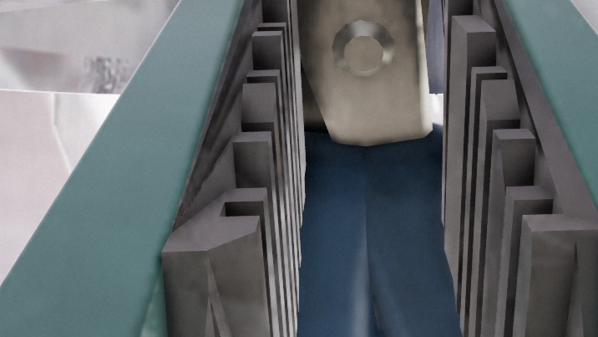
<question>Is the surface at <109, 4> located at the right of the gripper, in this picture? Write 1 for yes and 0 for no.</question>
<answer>0</answer>
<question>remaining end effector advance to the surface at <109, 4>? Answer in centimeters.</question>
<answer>Close to 1.0 centimeters.</answer>
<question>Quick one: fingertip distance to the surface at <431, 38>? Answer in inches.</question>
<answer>That's about 1.0 inches.</answer>
